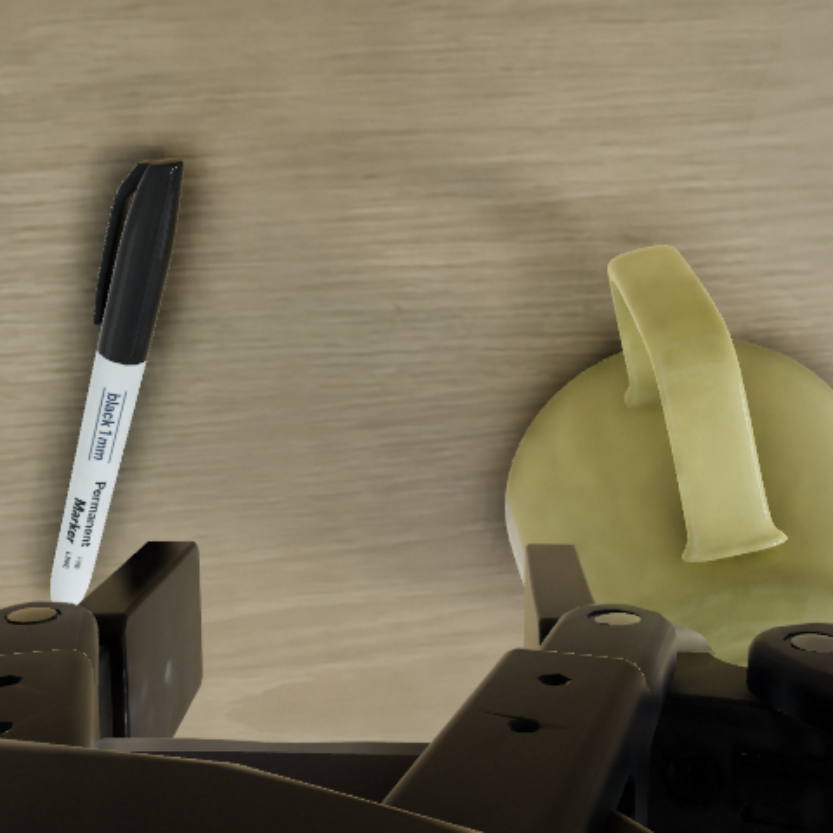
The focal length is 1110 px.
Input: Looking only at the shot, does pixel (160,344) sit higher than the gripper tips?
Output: yes
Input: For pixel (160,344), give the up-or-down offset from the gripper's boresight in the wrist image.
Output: up by 2.9 cm
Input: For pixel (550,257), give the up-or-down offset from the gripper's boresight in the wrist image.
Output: up by 5.2 cm
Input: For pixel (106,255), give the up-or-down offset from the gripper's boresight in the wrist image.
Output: up by 5.2 cm
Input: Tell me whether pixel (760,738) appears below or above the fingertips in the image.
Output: below
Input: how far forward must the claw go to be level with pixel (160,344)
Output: roughly 13.6 cm
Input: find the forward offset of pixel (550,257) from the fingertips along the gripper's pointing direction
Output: roughly 12.8 cm
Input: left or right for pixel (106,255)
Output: left
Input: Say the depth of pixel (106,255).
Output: roughly 27.3 cm
